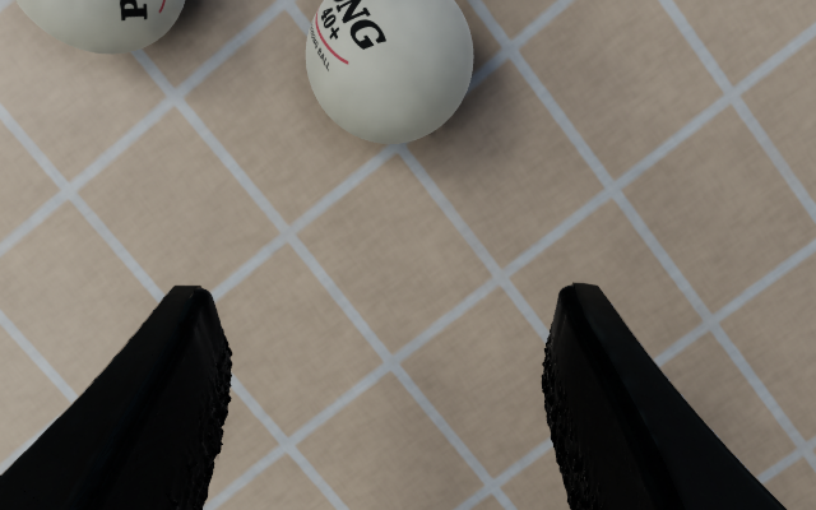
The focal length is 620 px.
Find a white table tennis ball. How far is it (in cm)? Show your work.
Position in the image: (389, 51)
Edge pixels: (307, 72), (471, 72)
Apparent size = 471 - 307 = 164 px
True size: about 3.7 cm
Distance = focal length * true size / apparent size = 620 * 3.7 / 164 = 14.0 cm
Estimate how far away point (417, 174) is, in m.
0.17
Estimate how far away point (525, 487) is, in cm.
18.4
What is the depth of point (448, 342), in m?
0.18
